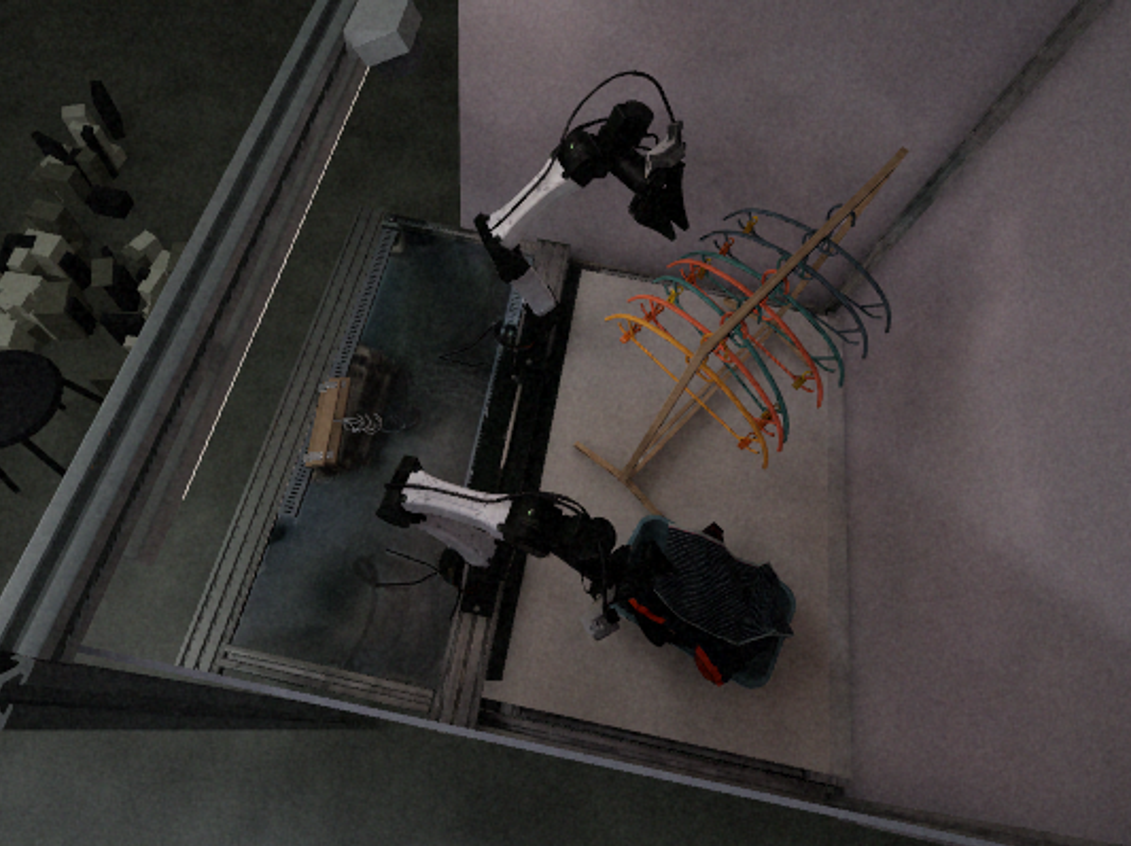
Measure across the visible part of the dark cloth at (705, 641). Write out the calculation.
Real size ~ 23.3 cm
Opposite edges: (634, 607), (748, 662)
Size in the image = sqrt((748 - 634)**2 + (662 - 607)**2) = 127 px
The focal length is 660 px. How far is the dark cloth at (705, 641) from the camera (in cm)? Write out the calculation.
Distance from the camera = focal length * real size / size in the image = 660 * 23.3 / 127 = 121.1 cm
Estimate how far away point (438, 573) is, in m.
1.406
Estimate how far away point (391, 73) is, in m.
0.675
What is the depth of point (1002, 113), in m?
1.223
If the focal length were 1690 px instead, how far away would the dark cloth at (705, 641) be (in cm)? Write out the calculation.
Distance from the camera = focal length * real size / size in the image = 1690 * 23.3 / 127 = 310.1 cm
